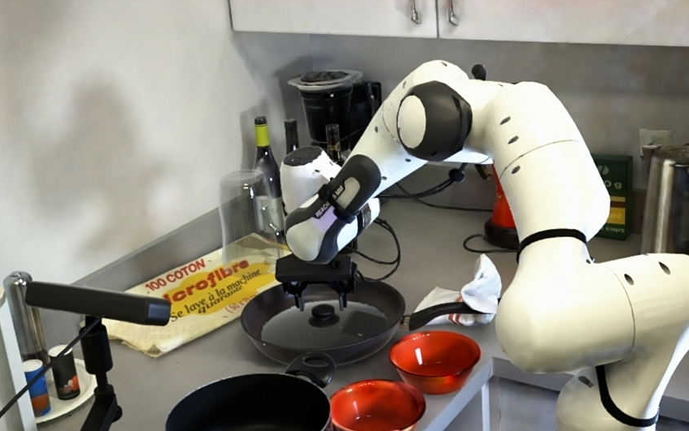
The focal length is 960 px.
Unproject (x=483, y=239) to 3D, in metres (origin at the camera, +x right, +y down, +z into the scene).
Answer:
(0.322, 0.054, 2.223)

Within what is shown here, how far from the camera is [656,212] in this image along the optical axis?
6.158 feet

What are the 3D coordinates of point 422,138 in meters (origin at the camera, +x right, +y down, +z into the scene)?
(0.099, -0.097, 1.206)

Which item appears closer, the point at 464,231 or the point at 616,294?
the point at 616,294

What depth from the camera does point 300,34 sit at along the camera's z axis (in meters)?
2.46

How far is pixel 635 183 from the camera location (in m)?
2.16

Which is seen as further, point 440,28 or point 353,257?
point 353,257

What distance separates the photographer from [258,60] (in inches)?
91.84

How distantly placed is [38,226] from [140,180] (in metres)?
0.28

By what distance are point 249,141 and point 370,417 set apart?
38.45 inches

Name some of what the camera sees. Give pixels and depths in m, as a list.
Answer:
- dark frying pan (264, 308): 1.895 m
- red bowl (372, 419): 1.552 m

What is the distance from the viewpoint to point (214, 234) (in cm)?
224.7

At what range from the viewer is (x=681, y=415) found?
155.8cm

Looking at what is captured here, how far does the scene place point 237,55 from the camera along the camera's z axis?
226.0 cm

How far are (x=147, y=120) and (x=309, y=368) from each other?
777 millimetres

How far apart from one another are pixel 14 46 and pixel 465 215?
114.8 cm

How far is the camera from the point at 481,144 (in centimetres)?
119.2

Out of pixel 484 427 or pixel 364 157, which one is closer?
pixel 364 157
